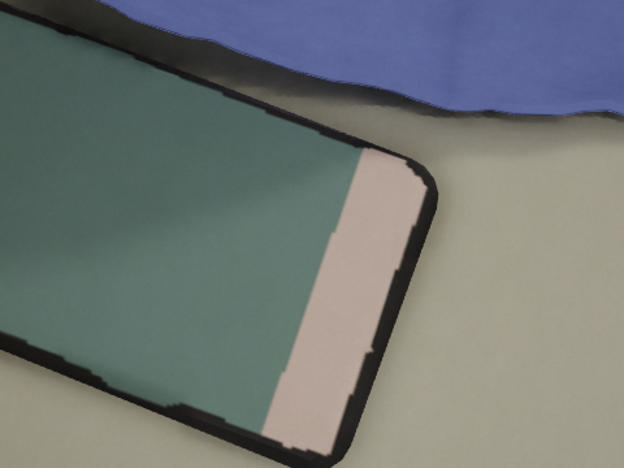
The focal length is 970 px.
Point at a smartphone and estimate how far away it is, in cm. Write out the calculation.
Position in the image: (204, 222)
Endpoints: (40, 364), (156, 61)
Apparent size = √((156 − 40)² + (364 − 61)²) = 324 px
Actual size ≈ 7.4 cm
Distance = focal length × actual size ÷ apparent size = 970 × 7.4 ÷ 324 = 22.2 cm
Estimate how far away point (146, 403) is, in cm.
21.1
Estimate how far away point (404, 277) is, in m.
0.218
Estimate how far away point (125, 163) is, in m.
0.219
